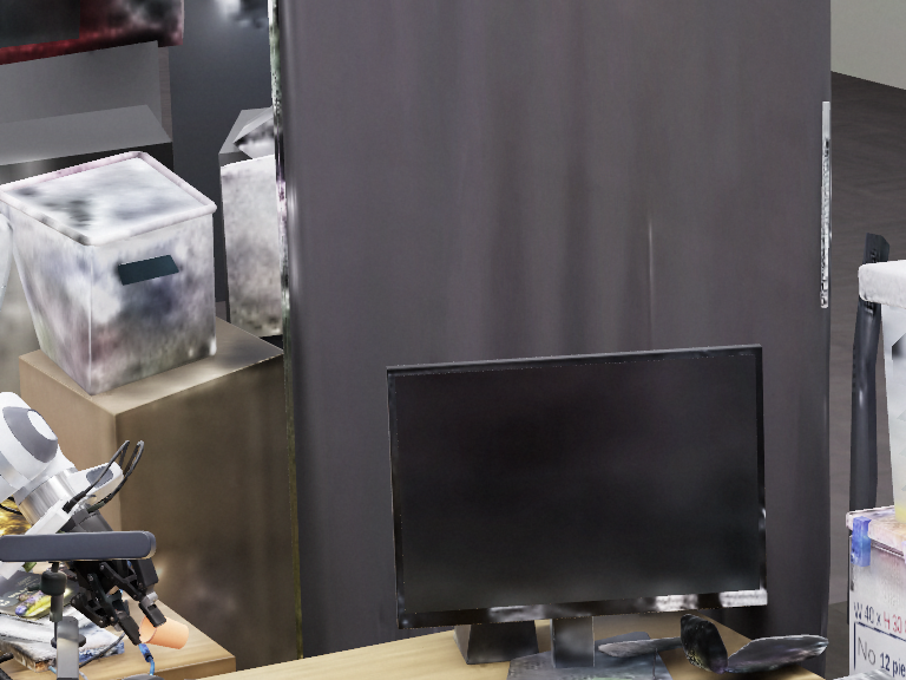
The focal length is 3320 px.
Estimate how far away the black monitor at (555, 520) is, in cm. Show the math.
Real size ≈ 49.8 cm
Opposite edges: (392, 531), (765, 508)
Apparent size = √((765 - 392)² + (531 - 508)²) = 374 px
Distance = focal length × real size / apparent size = 3320 × 49.8 / 374 = 442.1 cm
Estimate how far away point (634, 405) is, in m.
4.369
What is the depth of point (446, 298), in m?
5.643
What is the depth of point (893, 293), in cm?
436.4
